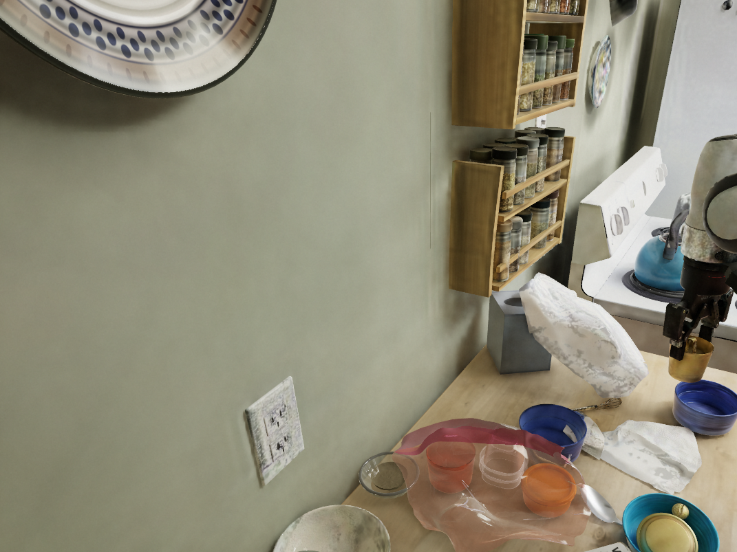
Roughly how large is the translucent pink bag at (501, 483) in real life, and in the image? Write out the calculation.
Real span: about 24.7 cm
Opposite edges: (407, 494), (582, 475)
Apparent span = sqrt((582 - 407)^2 + (494 - 475)^2) = 176 px
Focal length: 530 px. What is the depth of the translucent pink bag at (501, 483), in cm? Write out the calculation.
Distance from the camera = focal length * real span / apparent span = 530 * 24.7 / 176 = 74.4 cm
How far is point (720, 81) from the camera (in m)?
1.86
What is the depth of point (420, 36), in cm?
70.5
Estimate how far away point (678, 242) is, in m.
1.34
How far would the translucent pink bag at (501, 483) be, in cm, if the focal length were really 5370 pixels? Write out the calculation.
Distance from the camera = focal length * real span / apparent span = 5370 * 24.7 / 176 = 753.6 cm
